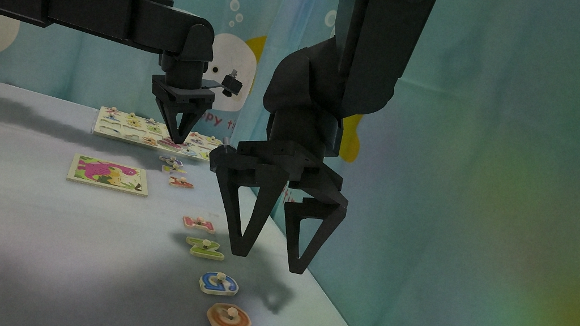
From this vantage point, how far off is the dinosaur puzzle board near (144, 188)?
61.9 cm.
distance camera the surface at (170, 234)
52.8 cm.
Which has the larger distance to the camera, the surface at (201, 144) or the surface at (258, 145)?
The surface at (201, 144).
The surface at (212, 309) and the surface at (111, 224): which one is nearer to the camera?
The surface at (212, 309).
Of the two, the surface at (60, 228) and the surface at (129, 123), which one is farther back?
The surface at (129, 123).
